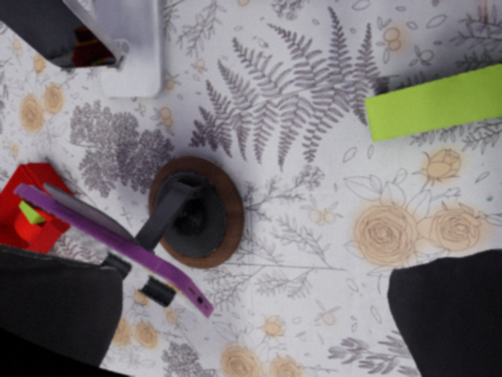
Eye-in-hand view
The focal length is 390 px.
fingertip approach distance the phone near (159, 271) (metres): 0.073
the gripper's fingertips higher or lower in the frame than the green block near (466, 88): lower
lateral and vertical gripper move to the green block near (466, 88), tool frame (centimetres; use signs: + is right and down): (10.9, -2.6)
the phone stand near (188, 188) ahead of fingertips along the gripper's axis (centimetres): 17.5
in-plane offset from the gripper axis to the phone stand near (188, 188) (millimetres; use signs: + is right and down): (-48, 60)
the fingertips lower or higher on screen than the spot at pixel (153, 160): lower
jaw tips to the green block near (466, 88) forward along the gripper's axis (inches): 4.4
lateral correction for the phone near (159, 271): left
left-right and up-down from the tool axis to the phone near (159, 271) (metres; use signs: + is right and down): (-0.049, 0.060)
